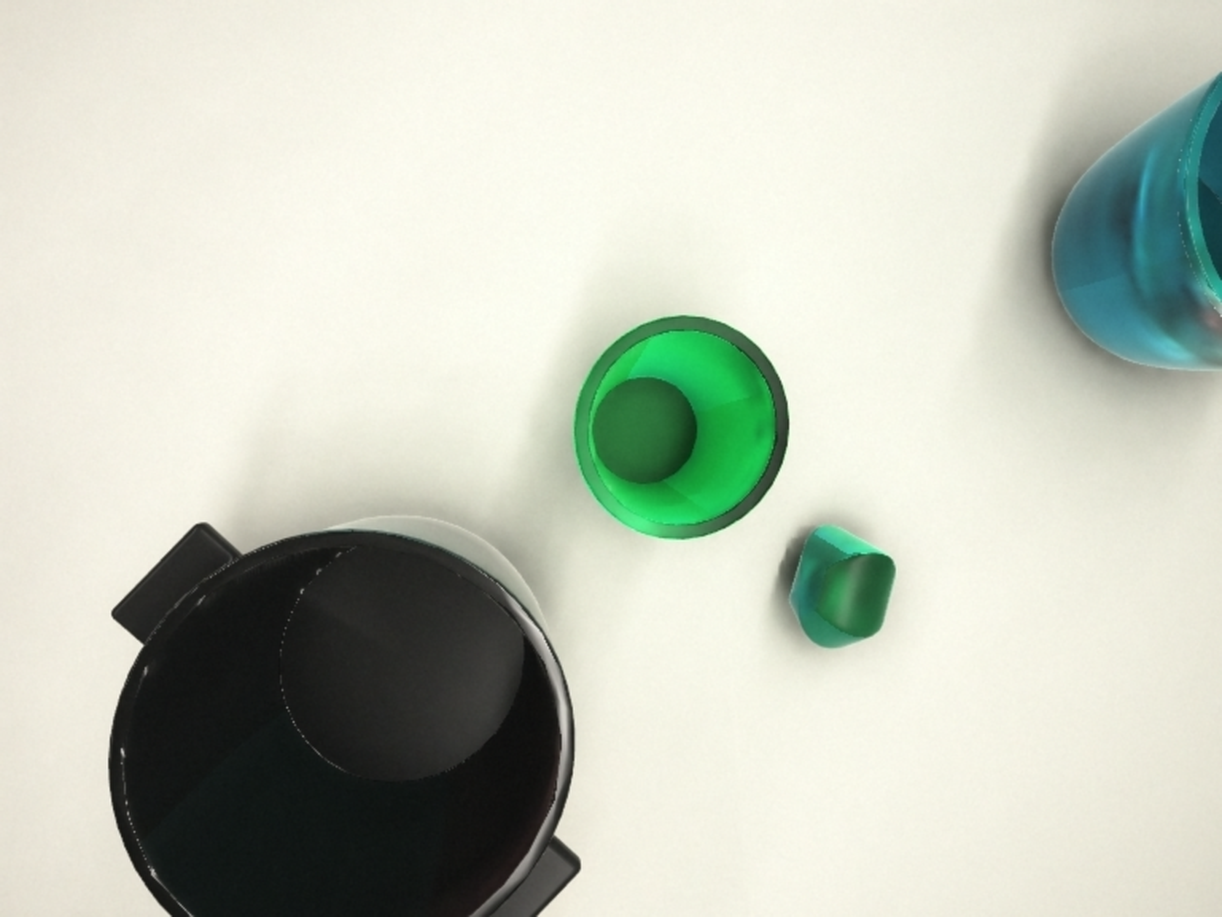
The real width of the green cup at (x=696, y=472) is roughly 0.060 m.
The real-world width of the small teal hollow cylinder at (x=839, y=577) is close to 0.032 m.
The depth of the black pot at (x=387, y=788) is 0.263 m.
